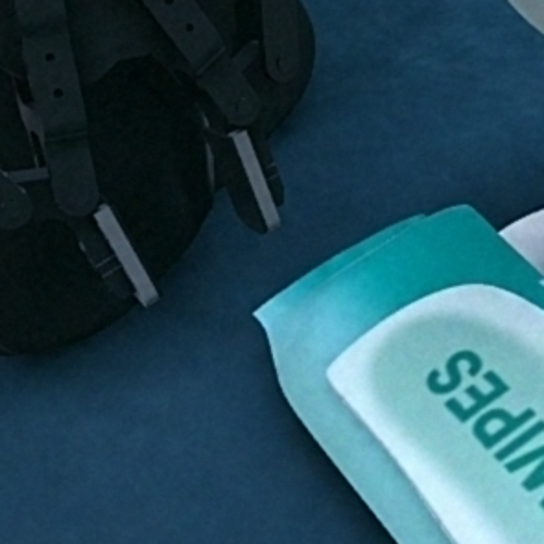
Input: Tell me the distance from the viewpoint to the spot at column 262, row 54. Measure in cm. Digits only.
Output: 22.8
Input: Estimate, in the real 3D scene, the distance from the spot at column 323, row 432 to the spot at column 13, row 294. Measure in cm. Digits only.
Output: 13.7
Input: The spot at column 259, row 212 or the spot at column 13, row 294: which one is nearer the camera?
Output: spot at column 259, row 212
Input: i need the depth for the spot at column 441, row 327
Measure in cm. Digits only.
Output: 22.5
